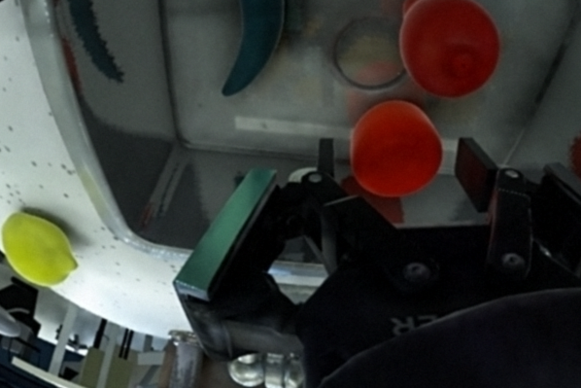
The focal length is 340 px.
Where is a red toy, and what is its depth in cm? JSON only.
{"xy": [380, 136], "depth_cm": 15.2}
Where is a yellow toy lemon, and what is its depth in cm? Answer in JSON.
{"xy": [49, 260], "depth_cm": 13.0}
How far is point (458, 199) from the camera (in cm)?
19.9
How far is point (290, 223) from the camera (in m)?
0.13
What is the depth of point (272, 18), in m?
0.13
